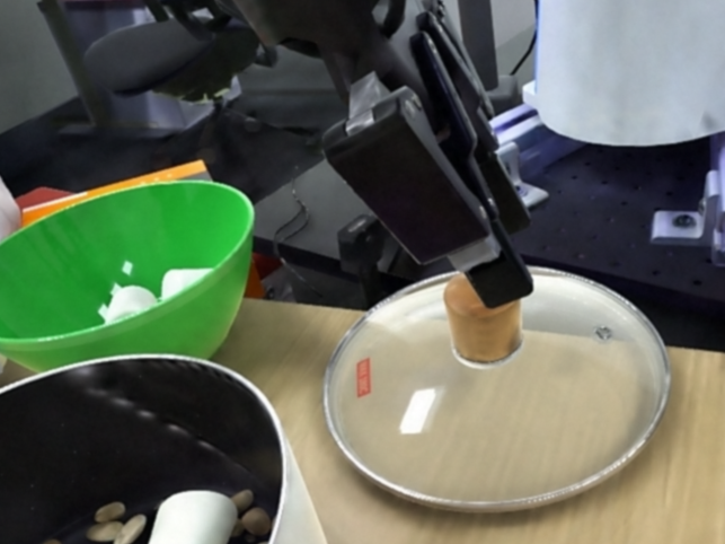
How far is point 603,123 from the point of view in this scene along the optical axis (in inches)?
17.37

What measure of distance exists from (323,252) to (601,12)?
25.8 cm

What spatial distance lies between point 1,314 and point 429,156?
300 mm

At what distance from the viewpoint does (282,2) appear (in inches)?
8.24

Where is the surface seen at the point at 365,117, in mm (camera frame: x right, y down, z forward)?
(1, -44, 194)

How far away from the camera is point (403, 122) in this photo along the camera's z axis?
187 millimetres

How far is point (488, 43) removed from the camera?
2.172 feet

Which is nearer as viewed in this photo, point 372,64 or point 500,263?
point 372,64

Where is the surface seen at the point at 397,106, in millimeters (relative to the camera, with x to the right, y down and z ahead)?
(10, -46, 187)

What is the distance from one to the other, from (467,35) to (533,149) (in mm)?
178

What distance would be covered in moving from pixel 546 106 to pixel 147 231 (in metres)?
0.292

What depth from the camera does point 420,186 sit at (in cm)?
20.3

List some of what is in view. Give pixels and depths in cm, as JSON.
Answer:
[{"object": "glass pot lid", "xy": [515, 427], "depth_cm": 27.7}]

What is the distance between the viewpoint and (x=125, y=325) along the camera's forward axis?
32.3cm

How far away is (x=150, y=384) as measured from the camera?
0.923ft

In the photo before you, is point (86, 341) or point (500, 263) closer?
point (500, 263)

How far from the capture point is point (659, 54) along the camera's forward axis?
410 millimetres
